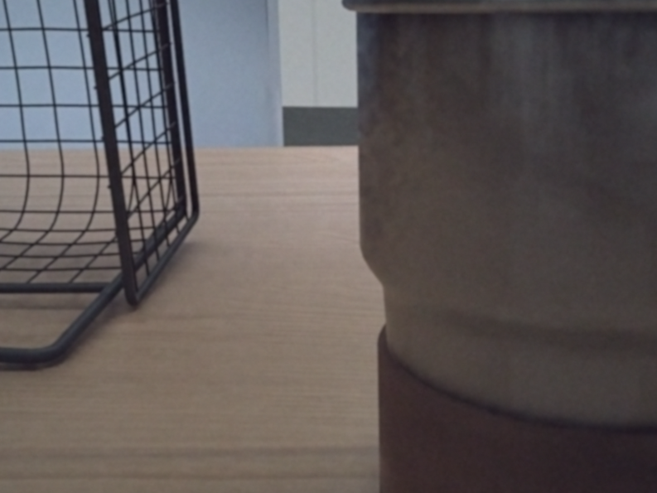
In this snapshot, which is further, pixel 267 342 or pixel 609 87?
pixel 267 342

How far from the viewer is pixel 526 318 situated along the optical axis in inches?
4.42

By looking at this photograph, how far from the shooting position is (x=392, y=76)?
119 mm

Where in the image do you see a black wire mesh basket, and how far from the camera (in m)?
(101, 80), 0.232 m

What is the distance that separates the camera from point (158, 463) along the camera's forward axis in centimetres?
17.2

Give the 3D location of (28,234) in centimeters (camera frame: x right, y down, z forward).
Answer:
(-11.0, -0.4, 34.3)

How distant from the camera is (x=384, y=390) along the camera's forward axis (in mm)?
142

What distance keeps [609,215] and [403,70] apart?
3.2cm

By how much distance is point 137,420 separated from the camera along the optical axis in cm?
19.0

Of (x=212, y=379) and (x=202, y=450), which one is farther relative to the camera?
(x=212, y=379)

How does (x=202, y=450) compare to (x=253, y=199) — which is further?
(x=253, y=199)

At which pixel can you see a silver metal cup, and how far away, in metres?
[564, 251], 0.108 metres

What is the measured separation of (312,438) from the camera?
18.0cm

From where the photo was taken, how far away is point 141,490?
16.3 cm

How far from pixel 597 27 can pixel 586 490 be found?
0.058m

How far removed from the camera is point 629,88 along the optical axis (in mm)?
101

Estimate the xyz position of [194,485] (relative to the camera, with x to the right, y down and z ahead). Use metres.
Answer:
(-0.024, 0.042, 0.164)

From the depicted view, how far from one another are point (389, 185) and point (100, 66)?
13.1 cm

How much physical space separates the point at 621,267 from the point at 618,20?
2.8 cm
